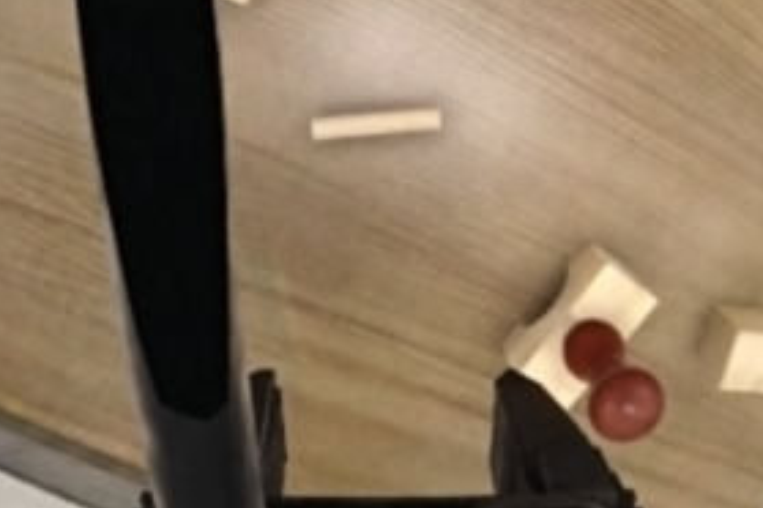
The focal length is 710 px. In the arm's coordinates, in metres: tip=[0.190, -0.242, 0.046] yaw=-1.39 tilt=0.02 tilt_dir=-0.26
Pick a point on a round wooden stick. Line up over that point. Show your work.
Round wooden stick: pixel (376, 121)
Spot straight below the gripper: (378, 241)
Gap right in the image ≈ -0.002 m
Gap up in the image ≈ 0.051 m
Image right, in the arm's axes = (cos(yaw), sin(yaw)) = (cos(-1.39), sin(-1.39)) = (0.180, -0.984)
Image up, in the arm's axes = (-sin(yaw), cos(yaw)) = (0.984, 0.180)
Move = gap right × image right + gap up × image up = -0.002 × (0.180, -0.984) + 0.051 × (0.984, 0.180) = (0.050, 0.011) m
Target = tip + move = (0.190, -0.242) + (0.050, 0.011) = (0.240, -0.231) m
Distance to move = √(0.050² + 0.011²) = 0.051 m
Lined up before moving (within 0.02 m)? 0.051 ≥ 0.02, so no
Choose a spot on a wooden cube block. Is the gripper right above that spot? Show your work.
Wooden cube block: pixel (734, 356)
Spot straight below the gripper: (378, 241)
Gap right in the image ≈ 0.153 m
Gap up in the image ≈ -0.040 m
Image right, in the arm's axes = (cos(yaw), sin(yaw)) = (cos(-1.39), sin(-1.39)) = (0.180, -0.984)
Image up, in the arm's axes = (-sin(yaw), cos(yaw)) = (0.984, 0.180)
Move = gap right × image right + gap up × image up = 0.153 × (0.180, -0.984) + (-0.040) × (0.984, 0.180) = (-0.012, -0.158) m
Target = tip + move = (0.190, -0.242) + (-0.012, -0.158) = (0.178, -0.400) m
Distance to move = √((-0.012)² + (-0.158)²) = 0.158 m
Lined up (within 0.02 m)? 0.158 ≥ 0.02, so no
